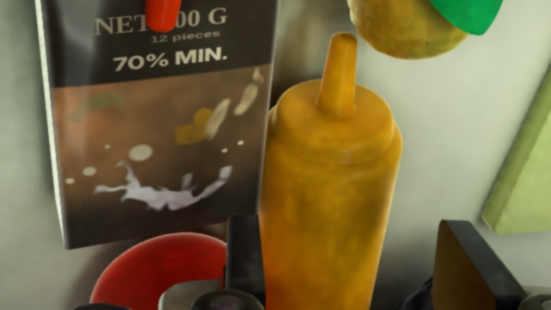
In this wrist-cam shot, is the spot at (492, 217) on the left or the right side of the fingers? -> Right
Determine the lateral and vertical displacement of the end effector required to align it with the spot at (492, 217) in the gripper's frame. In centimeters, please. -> Right by 6.2 cm, down by 2.5 cm
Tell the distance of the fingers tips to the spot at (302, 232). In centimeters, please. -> Approx. 1.9 cm
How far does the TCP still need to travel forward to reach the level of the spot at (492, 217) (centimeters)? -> Approx. 7.7 cm
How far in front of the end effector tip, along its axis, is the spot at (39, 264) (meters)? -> Approx. 0.036 m
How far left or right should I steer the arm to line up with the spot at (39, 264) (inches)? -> Left by 3.1 in
